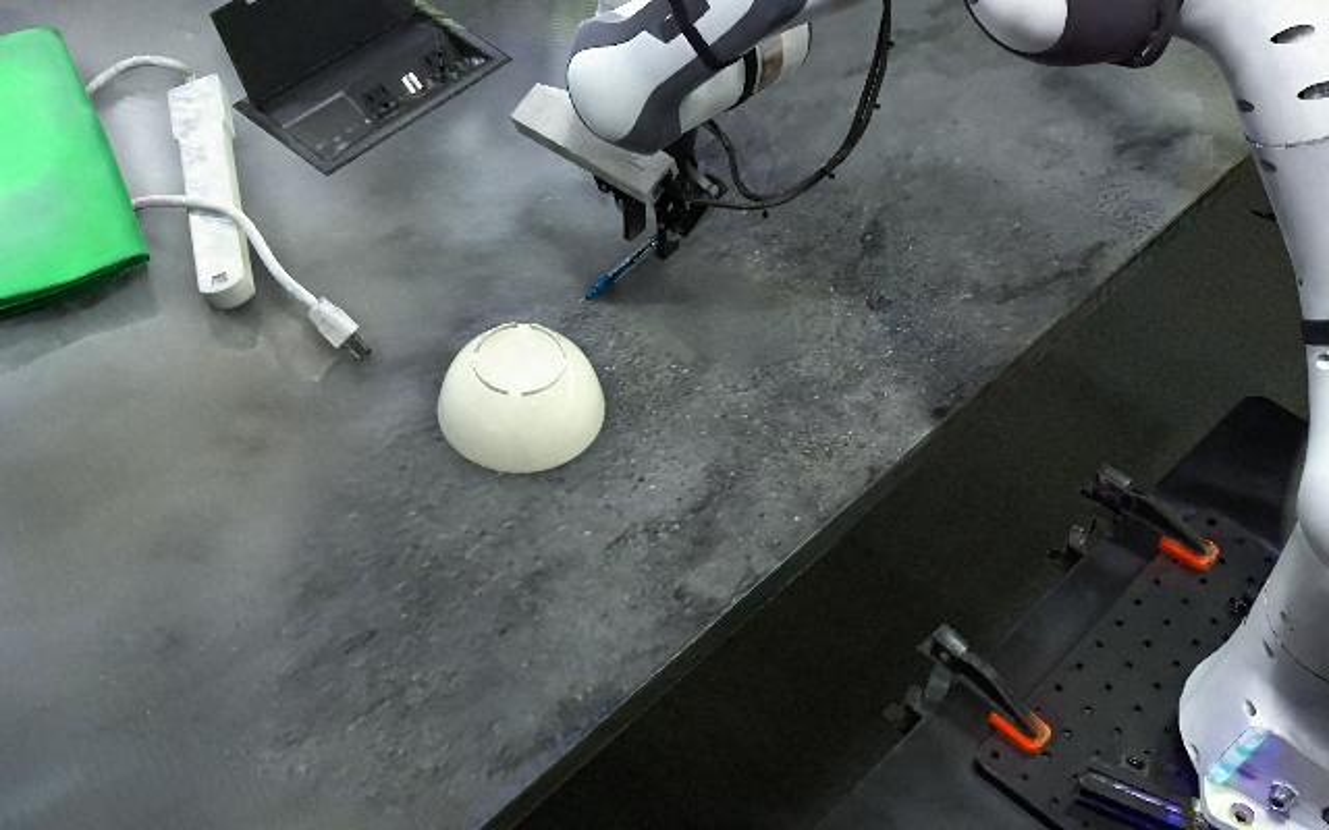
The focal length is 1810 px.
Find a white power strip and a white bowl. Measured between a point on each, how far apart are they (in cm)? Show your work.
White power strip: pixel (210, 237), depth ≈ 149.9 cm
White bowl: pixel (543, 413), depth ≈ 137.0 cm
Gap across the image ≈ 32.0 cm
Depth gap = 149.9 - 137.0 = 12.9 cm
Distance = sqrt(gap across the image^2 + depth gap^2) = sqrt(32.0^2 + 12.9^2) = 34.5 cm
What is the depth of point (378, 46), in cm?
171.8
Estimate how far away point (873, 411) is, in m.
1.446
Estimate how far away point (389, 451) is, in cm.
140.1
